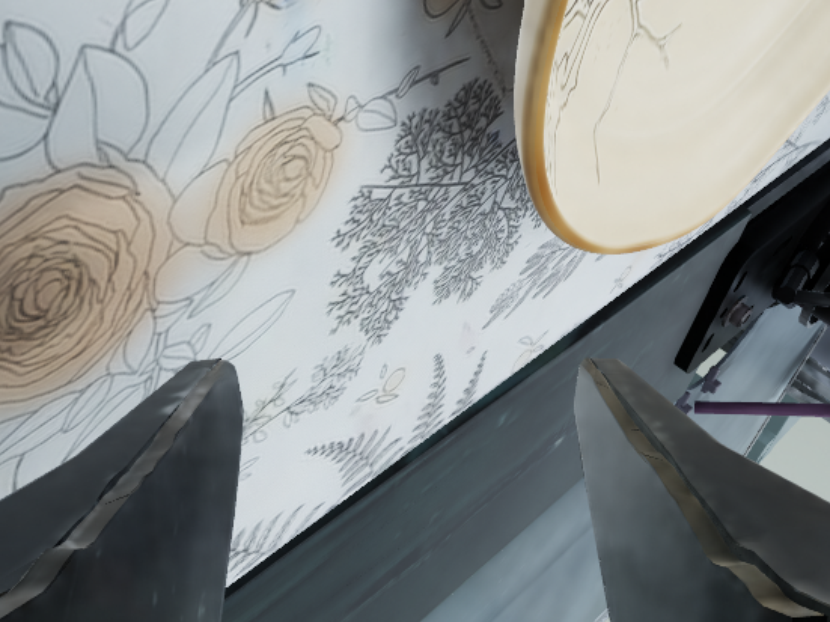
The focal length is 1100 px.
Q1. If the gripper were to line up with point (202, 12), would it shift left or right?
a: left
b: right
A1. a

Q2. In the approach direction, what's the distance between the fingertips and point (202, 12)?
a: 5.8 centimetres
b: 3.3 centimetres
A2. b

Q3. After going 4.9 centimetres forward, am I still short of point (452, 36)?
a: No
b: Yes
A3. b

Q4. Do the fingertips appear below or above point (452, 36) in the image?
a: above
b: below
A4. b

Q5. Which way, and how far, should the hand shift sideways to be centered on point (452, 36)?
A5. 0.9 centimetres to the right.

